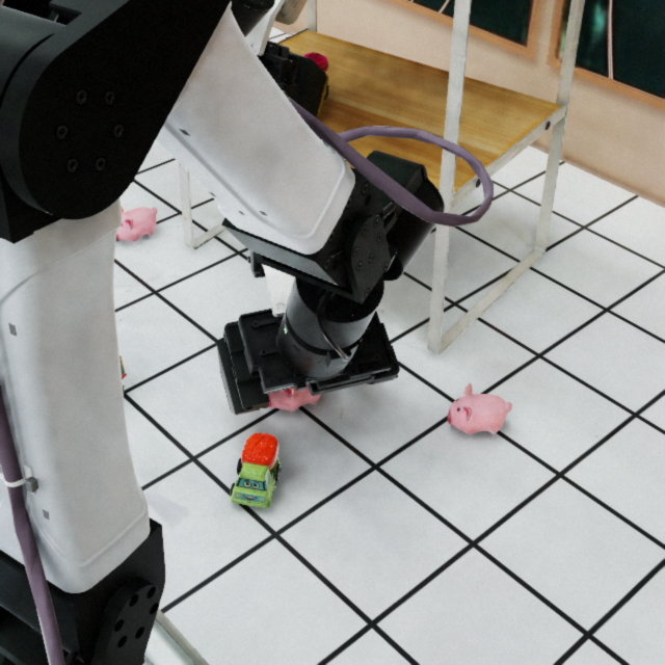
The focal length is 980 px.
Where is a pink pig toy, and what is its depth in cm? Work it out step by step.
Location: (460, 413)
Edge pixels: (455, 400), (502, 425)
Apparent size = sqrt((502 - 455)^2 + (425 - 400)^2) = 53 px
Physical size: about 4.2 cm
Depth = focal length * physical size / apparent size = 980 * 4.2 / 53 = 77.7 cm
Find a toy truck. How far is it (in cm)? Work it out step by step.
Location: (253, 469)
Edge pixels: (249, 504), (268, 434)
Apparent size = sqrt((268 - 249)^2 + (504 - 434)^2) = 73 px
Physical size: about 5.3 cm
Depth = focal length * physical size / apparent size = 980 * 5.3 / 73 = 71.2 cm
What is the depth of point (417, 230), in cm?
64.8
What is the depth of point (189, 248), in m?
0.981
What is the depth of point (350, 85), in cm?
90.8
